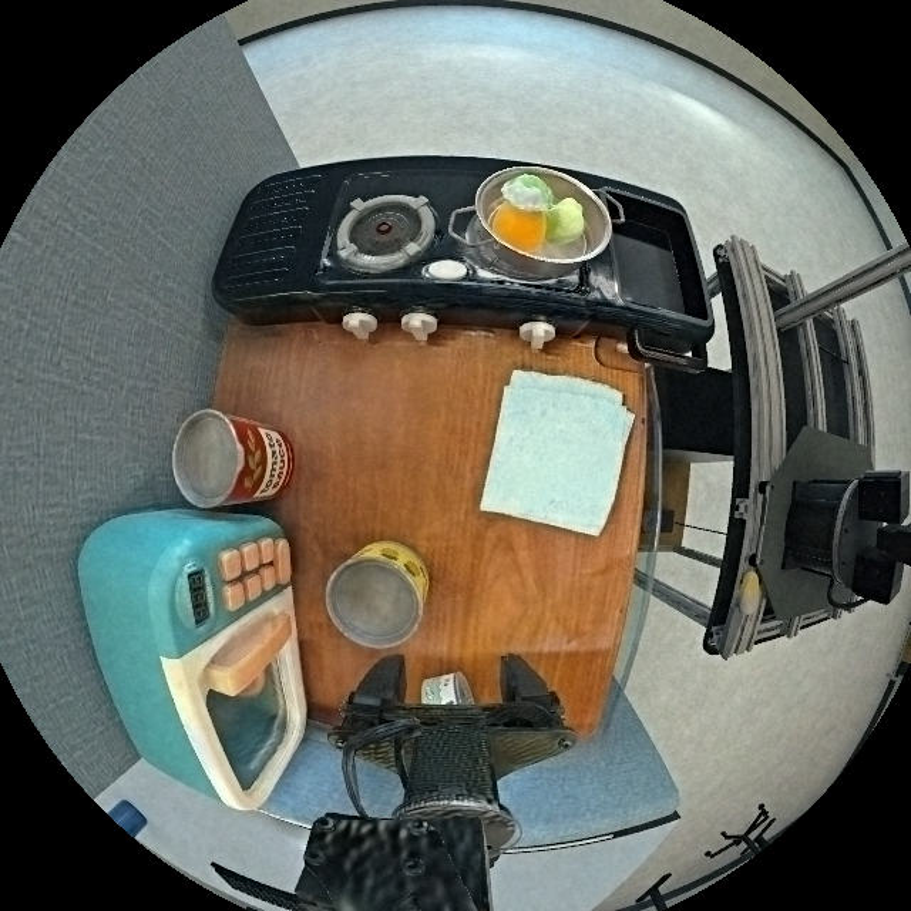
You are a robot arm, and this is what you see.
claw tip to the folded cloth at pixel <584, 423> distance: 204 millimetres
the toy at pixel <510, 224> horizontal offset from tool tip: 38 millimetres to the right
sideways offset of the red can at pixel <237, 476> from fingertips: 135 millimetres to the left
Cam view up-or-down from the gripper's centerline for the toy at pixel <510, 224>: Up
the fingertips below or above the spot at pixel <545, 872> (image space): Above
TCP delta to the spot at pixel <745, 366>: 322 millimetres to the right, 225 millimetres up, 98 millimetres forward
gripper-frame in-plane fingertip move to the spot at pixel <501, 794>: 47 millimetres to the right, 217 millimetres down
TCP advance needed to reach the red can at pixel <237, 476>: 12 millimetres
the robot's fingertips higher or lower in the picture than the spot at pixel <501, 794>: Higher
